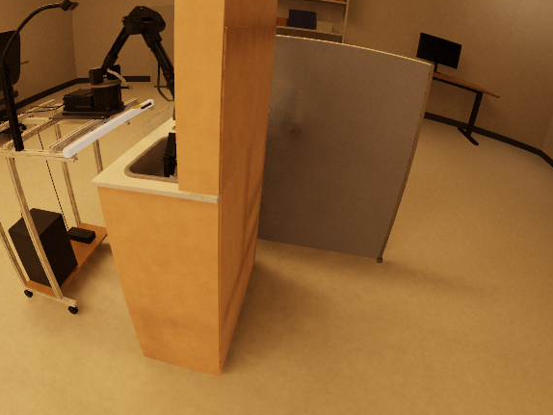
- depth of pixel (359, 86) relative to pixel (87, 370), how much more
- Approximately 1 ft.
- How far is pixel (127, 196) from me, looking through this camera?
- Approximately 2 ft.
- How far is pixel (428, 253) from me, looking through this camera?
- Approximately 5 ft.
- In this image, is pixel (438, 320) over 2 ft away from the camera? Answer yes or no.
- Yes.
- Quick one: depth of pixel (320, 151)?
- Approximately 4 ft.
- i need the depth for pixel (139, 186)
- Approximately 2 ft.
